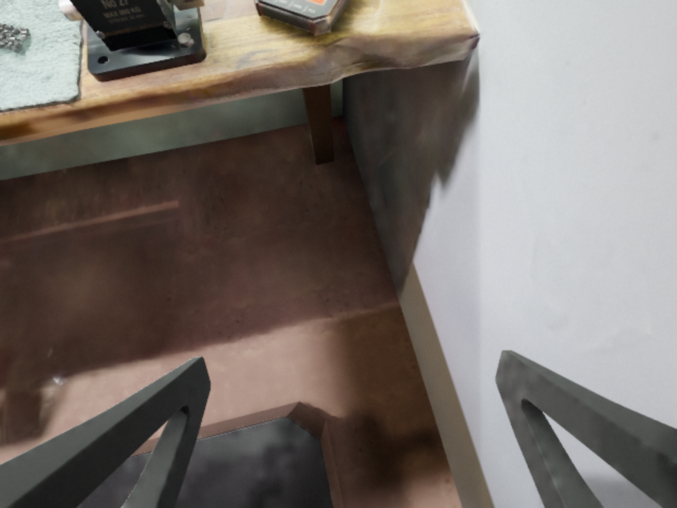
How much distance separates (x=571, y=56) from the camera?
219 mm

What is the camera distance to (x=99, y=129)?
1.02 meters

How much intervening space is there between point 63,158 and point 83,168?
0.199 feet

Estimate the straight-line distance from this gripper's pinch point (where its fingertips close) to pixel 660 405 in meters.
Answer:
0.26

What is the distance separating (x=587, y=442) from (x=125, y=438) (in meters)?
0.10

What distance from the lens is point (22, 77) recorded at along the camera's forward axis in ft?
0.96

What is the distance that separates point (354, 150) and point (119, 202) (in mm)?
873

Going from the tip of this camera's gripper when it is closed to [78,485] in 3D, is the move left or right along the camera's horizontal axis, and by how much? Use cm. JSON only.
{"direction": "left", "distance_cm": 5.2}

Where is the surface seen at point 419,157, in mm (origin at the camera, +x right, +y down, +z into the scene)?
(142, -170, 537)

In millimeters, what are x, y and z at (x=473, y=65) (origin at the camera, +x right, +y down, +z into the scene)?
(146, -204, 330)

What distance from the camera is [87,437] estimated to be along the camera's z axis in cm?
6.1

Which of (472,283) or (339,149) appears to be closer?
(472,283)

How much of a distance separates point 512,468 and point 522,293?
12.31 inches

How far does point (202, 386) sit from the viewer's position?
10.1 centimetres

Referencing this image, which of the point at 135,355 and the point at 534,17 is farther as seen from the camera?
the point at 135,355

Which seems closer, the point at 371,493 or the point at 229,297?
the point at 371,493

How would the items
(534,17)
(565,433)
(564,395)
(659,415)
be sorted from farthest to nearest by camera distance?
(565,433) > (534,17) > (659,415) > (564,395)

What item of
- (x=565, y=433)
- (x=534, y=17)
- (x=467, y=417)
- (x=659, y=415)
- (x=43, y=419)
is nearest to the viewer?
(x=659, y=415)

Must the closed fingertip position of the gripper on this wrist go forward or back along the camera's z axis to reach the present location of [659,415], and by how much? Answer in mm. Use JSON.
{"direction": "forward", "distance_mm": 112}

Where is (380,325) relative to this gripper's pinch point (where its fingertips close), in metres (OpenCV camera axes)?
(0.126, 0.184, 0.849)

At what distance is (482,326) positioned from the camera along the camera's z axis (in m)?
0.45

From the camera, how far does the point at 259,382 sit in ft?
2.99

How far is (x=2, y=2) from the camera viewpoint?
0.32 metres

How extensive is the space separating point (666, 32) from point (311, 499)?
80.2cm

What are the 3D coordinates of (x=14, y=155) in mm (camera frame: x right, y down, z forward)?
(-1108, -338, 1045)

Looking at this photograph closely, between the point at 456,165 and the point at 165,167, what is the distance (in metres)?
1.10

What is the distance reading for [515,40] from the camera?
265mm
